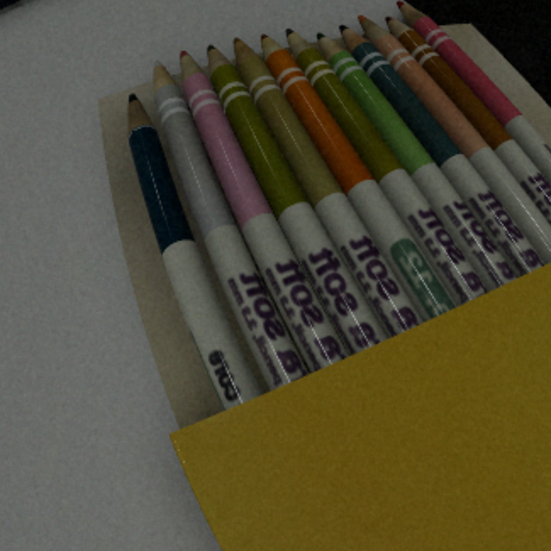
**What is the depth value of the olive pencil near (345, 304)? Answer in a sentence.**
The olive pencil near (345, 304) appears at a camera distance of 7.9 centimetres.

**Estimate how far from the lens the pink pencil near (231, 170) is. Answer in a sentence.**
Relative to the camera, the pink pencil near (231, 170) sits at a depth of 9.3 centimetres.

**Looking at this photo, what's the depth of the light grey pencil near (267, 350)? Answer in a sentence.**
The distance from the camera to the light grey pencil near (267, 350) is 7.6 centimetres.

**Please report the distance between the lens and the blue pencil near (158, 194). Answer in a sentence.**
Along the camera's viewing axis, the blue pencil near (158, 194) is 9.0 centimetres out.

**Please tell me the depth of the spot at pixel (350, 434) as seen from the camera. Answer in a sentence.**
The estimated depth of the spot at pixel (350, 434) from the camera is 6.7 centimetres.

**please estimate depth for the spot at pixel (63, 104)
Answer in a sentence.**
Measured from the camera, the spot at pixel (63, 104) is 11.7 centimetres away.

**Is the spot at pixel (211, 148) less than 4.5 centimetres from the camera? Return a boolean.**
False

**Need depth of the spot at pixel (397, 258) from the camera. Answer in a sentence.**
Relative to the camera, the spot at pixel (397, 258) sits at a depth of 8.3 centimetres.

